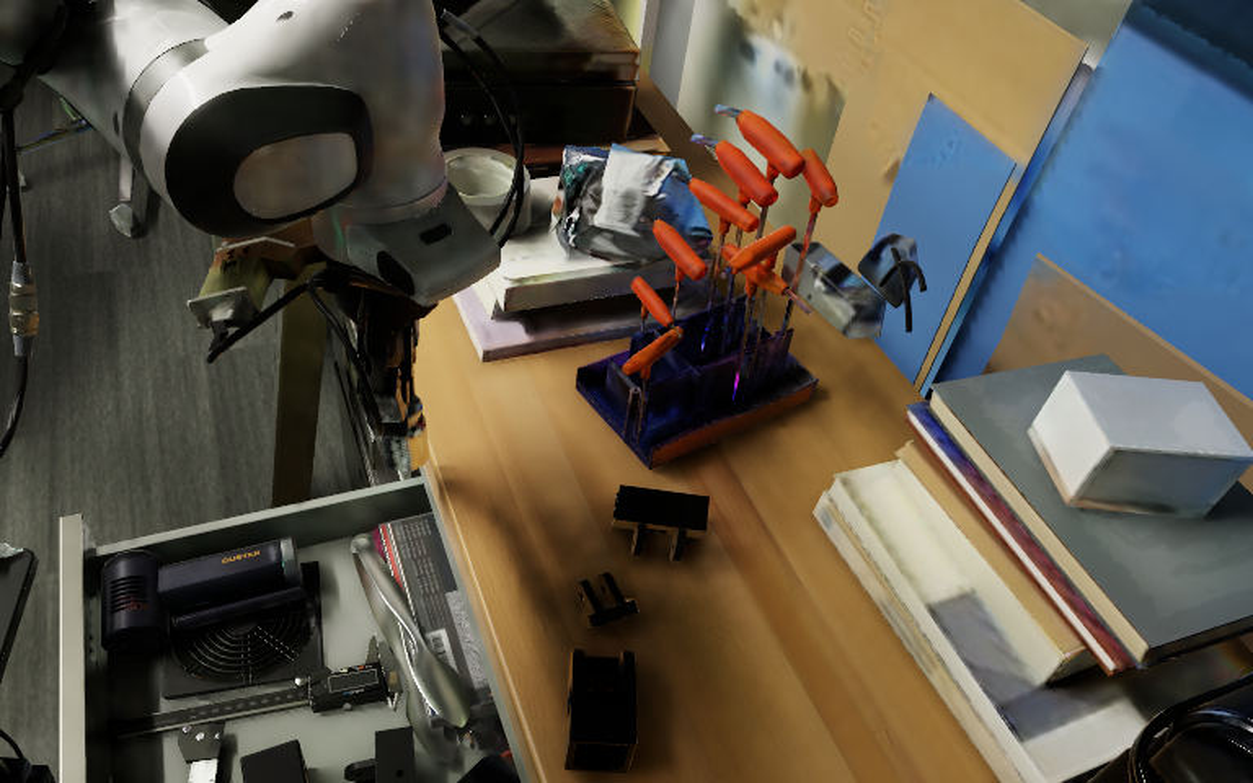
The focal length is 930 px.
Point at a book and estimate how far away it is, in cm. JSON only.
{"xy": [1111, 658], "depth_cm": 59.4}
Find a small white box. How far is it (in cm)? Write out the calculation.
Location: (1079, 429)
Edge pixels: (1134, 513), (1146, 376)
Apparent span = √((1146 − 1134)² + (513 − 376)²) = 138 px
True span ≈ 9.6 cm
Depth = focal length × true span / apparent span = 930 × 9.6 / 138 = 64.7 cm
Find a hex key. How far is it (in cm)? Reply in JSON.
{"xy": [827, 196], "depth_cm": 78.2}
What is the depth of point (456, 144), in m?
1.070
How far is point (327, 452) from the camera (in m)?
2.020
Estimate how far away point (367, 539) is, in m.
0.937
